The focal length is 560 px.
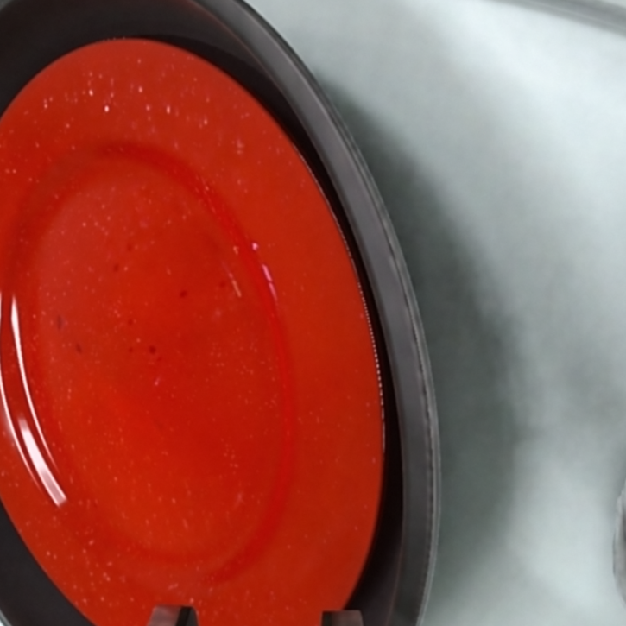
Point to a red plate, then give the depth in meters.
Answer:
[231,354], 0.181 meters

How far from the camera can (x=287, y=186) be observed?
14.0 centimetres

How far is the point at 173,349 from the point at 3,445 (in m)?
0.15

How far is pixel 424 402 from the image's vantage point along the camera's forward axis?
0.09 metres

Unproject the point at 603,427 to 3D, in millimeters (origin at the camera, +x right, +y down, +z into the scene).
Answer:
(75, 29, 128)

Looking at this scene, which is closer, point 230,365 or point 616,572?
point 616,572

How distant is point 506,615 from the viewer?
0.481 feet

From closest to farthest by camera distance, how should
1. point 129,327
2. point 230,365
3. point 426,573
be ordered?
point 426,573, point 230,365, point 129,327

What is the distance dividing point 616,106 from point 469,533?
4.91 inches

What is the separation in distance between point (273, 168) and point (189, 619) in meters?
0.11

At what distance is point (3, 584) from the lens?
0.25 meters

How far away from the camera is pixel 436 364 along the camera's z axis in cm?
15.2

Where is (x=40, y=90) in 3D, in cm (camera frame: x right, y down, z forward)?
(-11.2, -9.3, 19.8)

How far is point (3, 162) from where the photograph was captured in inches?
8.82

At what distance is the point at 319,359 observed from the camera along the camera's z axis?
14.5 cm

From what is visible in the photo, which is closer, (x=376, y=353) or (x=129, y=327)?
(x=376, y=353)

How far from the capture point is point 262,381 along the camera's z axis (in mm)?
175

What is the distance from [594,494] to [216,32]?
16.6 cm
